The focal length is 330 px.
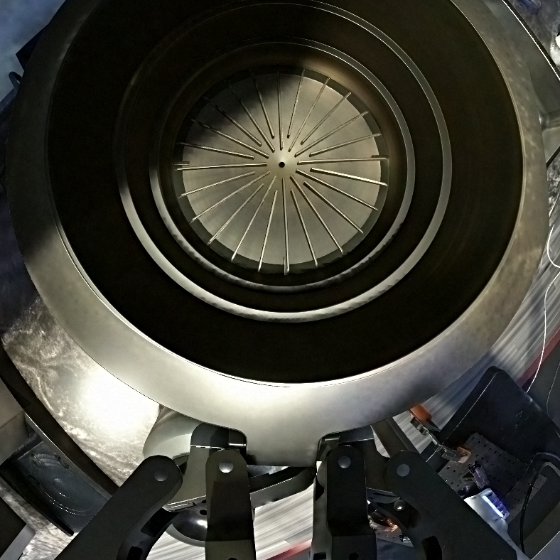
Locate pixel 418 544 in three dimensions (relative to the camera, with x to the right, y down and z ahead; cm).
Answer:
(4.7, 8.8, 7.6)

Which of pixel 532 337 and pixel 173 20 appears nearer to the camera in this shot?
pixel 173 20

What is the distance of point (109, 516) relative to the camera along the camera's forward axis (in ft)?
0.209

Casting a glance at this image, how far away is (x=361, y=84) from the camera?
14.6 cm

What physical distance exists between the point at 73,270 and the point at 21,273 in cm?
42.9

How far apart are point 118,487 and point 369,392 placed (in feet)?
1.762

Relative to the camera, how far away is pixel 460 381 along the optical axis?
1431 mm

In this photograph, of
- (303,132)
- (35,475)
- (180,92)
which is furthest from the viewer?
(35,475)

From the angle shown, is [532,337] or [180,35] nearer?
[180,35]

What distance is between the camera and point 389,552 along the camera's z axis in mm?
557

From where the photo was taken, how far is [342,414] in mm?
89

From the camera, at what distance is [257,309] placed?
4.86 inches

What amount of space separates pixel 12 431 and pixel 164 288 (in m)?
0.445

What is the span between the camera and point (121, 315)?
8.2 cm

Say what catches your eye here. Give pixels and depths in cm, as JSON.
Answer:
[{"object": "large round container", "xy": [173, 35], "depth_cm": 10.8}]

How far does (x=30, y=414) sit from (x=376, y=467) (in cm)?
50.2

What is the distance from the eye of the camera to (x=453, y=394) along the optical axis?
1.435 meters

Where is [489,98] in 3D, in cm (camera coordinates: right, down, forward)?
(8.0, -6.5, 9.1)
